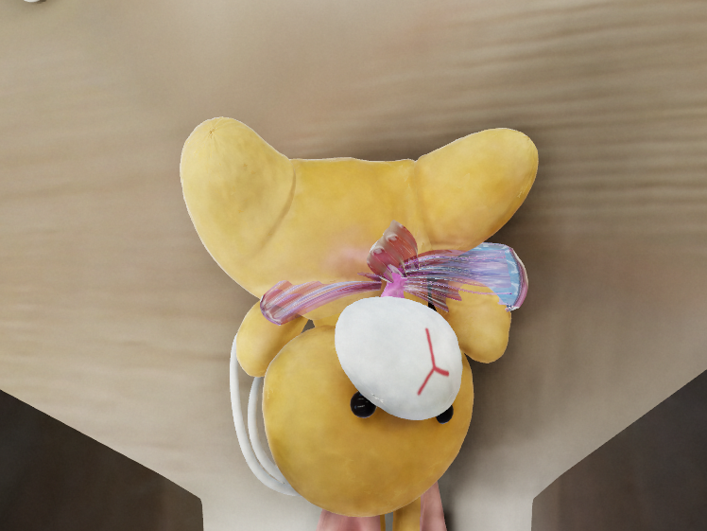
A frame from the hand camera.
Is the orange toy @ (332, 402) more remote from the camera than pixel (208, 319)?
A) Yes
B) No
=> B) No
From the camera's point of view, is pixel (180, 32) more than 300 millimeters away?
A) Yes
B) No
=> B) No
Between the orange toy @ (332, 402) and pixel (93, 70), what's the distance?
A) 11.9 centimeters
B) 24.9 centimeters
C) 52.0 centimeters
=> A) 11.9 centimeters
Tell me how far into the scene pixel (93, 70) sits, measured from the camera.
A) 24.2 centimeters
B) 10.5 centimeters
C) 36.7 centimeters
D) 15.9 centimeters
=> D) 15.9 centimeters
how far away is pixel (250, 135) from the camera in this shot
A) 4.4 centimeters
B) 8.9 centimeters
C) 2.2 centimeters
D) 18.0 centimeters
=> B) 8.9 centimeters
